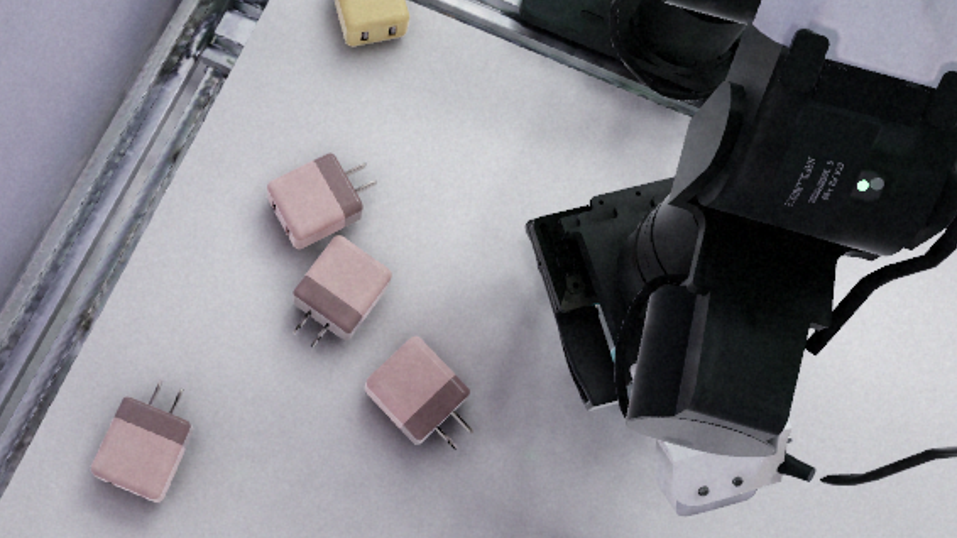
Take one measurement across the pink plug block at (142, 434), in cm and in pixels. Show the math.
Real span ≈ 4.3 cm
Edge pixels: (111, 421), (184, 453)
Span in the image = sqrt((184 - 111)^2 + (453 - 421)^2) = 80 px
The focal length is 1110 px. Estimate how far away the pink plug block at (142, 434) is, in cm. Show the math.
Depth = focal length * real span / span in the image = 1110 * 4.3 / 80 = 59.7 cm
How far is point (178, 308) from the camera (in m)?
0.65
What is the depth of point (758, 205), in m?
0.38
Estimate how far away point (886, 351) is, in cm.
65.4
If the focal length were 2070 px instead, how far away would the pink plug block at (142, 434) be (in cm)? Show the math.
Depth = focal length * real span / span in the image = 2070 * 4.3 / 80 = 111.3 cm
